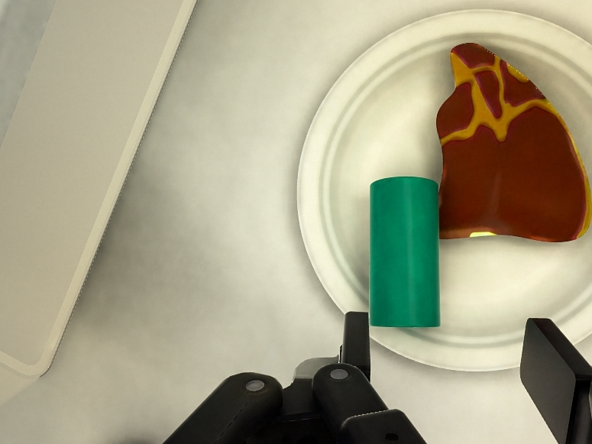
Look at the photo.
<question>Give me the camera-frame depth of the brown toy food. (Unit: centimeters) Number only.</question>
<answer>21.3</answer>
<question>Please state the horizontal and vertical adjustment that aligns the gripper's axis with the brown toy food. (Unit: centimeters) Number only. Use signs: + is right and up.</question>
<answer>3.9, 5.4</answer>
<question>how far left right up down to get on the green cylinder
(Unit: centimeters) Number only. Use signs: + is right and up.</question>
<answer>-1.5, 0.7</answer>
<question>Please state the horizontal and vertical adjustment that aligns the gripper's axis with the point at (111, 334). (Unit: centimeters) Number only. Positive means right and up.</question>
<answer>-15.3, -4.1</answer>
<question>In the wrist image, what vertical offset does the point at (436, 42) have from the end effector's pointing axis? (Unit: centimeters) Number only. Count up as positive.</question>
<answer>9.8</answer>
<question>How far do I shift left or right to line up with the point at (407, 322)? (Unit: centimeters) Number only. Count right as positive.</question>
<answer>-0.9</answer>
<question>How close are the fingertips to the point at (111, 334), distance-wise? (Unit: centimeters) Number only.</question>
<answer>17.9</answer>
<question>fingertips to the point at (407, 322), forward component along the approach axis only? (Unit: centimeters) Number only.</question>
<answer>2.9</answer>
